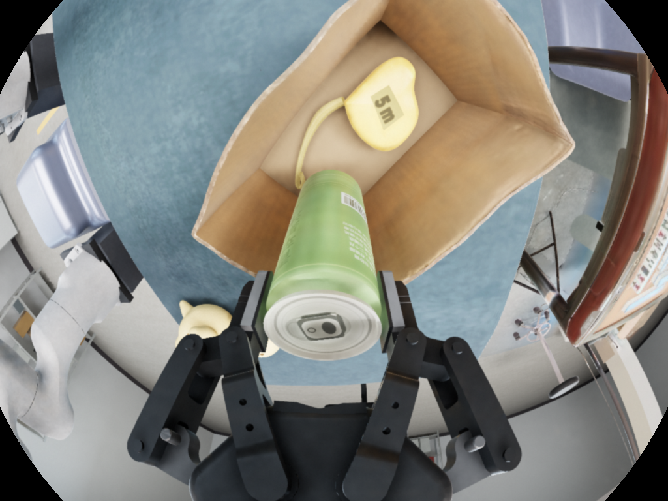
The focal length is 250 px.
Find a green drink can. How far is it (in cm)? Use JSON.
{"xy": [313, 290], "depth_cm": 9.5}
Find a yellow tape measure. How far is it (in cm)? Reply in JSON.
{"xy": [390, 87], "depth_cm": 19.6}
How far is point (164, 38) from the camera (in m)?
0.179
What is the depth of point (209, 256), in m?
0.373
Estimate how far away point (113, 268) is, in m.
0.409
